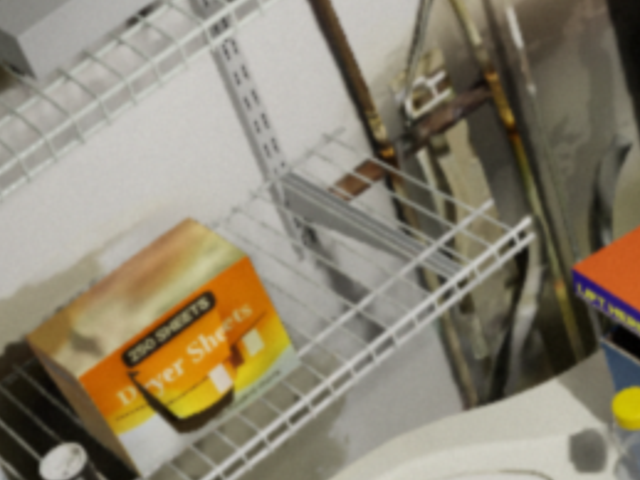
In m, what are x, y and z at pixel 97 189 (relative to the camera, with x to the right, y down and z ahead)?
(-0.220, -0.050, 1.743)

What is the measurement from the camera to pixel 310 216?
1839 millimetres

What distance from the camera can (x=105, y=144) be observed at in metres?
1.729

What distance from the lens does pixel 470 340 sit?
2.056 meters

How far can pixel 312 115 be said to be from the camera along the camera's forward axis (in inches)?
73.85

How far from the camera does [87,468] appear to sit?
4.749 feet

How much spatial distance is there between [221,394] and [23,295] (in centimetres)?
30.6

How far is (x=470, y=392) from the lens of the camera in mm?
2138

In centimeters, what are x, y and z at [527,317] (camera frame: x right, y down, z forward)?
(24.1, 9.1, 206.3)

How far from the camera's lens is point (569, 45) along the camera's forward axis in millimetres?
2072

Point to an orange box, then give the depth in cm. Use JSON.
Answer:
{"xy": [191, 308], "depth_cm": 149.6}

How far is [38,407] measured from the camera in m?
1.794
